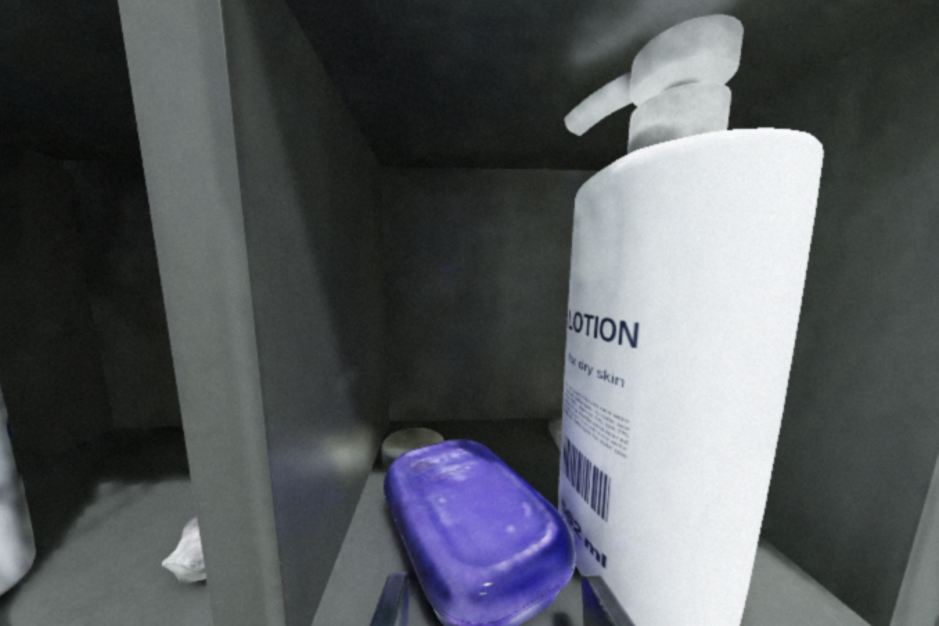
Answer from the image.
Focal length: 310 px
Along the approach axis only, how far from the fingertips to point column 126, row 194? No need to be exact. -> 0.11 meters
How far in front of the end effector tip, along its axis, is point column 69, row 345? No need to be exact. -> 0.13 meters
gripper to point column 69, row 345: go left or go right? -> left
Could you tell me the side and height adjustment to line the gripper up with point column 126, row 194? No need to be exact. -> left by 0.29 meters, up by 0.23 meters
